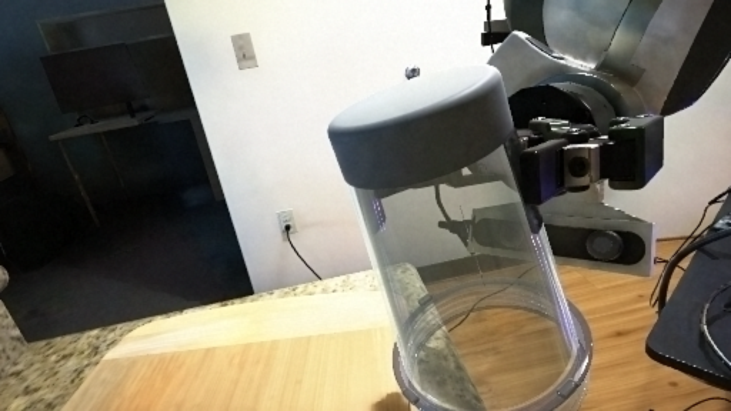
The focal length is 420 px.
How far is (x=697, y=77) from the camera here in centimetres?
30.7

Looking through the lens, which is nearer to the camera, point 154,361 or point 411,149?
point 411,149

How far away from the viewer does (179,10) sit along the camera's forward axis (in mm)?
1417

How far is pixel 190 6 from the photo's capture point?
1417 mm

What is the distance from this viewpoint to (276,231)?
1.764 meters

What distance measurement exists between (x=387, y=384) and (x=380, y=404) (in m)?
0.019

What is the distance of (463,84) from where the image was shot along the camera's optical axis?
0.503 ft

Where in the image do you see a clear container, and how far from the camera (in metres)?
(433, 254), 0.162 metres

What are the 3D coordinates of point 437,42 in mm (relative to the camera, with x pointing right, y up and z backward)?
(271, 614, -1577)

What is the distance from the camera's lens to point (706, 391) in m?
1.247

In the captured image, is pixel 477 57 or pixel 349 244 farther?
pixel 349 244

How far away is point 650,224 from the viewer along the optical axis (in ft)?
0.910

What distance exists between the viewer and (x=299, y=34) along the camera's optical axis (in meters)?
1.499

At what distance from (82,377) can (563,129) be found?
0.507 metres

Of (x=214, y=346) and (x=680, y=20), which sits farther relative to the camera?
(x=214, y=346)

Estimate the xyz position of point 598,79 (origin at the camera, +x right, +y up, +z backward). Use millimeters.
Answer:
(161, 87, -290)

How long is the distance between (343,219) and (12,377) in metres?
1.368

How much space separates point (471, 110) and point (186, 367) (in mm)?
356
